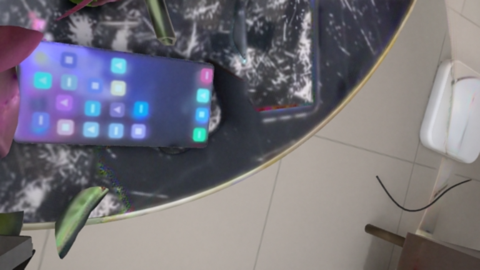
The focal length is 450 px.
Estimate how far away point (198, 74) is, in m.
0.342
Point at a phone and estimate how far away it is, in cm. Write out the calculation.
Location: (154, 95)
Opposite edges: (111, 145), (116, 50)
Apparent size = √((116 - 111)² + (145 - 50)²) = 95 px
True size ≈ 6.6 cm
Distance from the camera = focal length · true size / apparent size = 450 · 6.6 / 95 = 31.3 cm
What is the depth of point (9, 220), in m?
0.230
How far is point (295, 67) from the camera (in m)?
0.401
